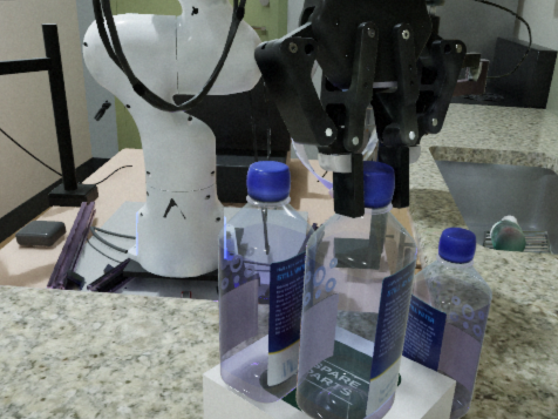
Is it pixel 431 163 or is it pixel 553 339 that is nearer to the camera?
pixel 553 339

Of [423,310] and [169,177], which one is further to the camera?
[169,177]

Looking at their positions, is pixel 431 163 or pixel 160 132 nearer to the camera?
pixel 160 132

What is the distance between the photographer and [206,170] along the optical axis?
0.903 metres

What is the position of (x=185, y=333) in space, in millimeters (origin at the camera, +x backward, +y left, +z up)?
(-644, 103, -139)

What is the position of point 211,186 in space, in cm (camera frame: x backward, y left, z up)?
(-92.4, 10.6, 3.6)

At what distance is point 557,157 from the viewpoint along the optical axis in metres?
1.417

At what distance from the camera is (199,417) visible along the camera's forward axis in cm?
51.8

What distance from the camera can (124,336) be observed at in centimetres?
63.7

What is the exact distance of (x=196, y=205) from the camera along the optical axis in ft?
2.980

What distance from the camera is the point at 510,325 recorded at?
67.1cm

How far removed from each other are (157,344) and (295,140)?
1.236ft

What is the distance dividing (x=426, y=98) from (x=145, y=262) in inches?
26.73

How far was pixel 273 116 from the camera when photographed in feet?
4.440

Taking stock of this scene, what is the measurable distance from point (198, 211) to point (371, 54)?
63.3 centimetres

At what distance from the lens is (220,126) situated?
1.377 meters

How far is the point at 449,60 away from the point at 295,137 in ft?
0.356
